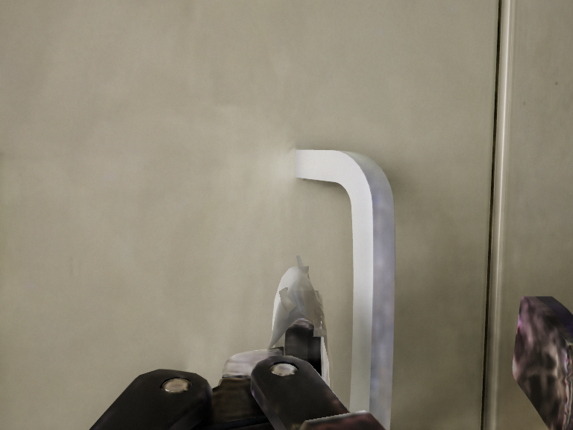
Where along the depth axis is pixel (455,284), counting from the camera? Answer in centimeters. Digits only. 24.3
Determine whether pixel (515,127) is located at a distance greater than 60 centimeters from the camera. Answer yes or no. No
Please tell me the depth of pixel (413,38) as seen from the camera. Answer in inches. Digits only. 8.8
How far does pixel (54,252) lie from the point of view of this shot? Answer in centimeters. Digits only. 15.0
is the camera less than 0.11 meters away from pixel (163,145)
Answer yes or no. No
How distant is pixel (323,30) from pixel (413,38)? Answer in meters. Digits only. 0.040
